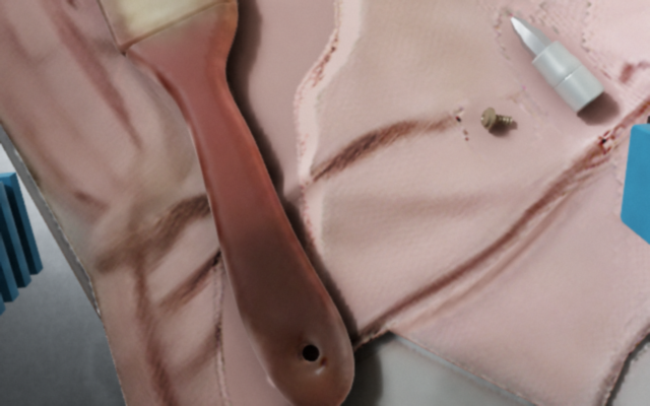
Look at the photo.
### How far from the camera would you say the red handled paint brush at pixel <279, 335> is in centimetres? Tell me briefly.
Around 16.9 cm.

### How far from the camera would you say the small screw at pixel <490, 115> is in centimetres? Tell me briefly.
Around 17.1 cm.

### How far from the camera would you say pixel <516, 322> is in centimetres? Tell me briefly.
Around 17.3 cm.

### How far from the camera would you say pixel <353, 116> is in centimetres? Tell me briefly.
Around 18.1 cm.

